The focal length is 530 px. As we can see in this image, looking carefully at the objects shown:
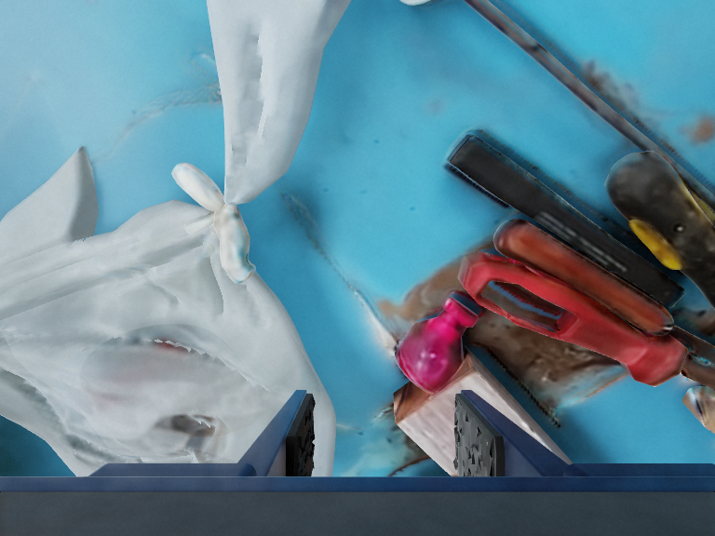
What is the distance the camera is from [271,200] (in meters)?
0.251

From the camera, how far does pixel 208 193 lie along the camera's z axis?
20.6 centimetres

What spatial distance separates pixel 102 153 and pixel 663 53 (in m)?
0.246

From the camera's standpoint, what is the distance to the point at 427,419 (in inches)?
10.54

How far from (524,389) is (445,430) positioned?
0.055 metres

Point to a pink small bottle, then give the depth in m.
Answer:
(426, 343), 0.259 m

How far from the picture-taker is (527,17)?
0.707 ft

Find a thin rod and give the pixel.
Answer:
[574,87]

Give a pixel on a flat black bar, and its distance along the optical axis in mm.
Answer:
[465, 158], 228 mm

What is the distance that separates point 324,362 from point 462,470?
0.449 feet

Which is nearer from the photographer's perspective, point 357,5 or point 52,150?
point 357,5

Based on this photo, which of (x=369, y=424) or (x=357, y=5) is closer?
(x=357, y=5)

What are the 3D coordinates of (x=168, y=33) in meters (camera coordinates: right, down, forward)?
(-0.078, -0.098, 0.221)

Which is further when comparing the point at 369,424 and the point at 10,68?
the point at 369,424

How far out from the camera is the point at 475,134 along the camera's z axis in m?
0.236

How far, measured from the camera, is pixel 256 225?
25.6cm

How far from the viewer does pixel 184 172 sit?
20.4 centimetres

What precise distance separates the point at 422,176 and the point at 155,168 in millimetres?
123

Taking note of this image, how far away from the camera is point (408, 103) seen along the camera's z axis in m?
0.231

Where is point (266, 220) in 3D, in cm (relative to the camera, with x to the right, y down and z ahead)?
(-4.3, -2.3, 25.5)
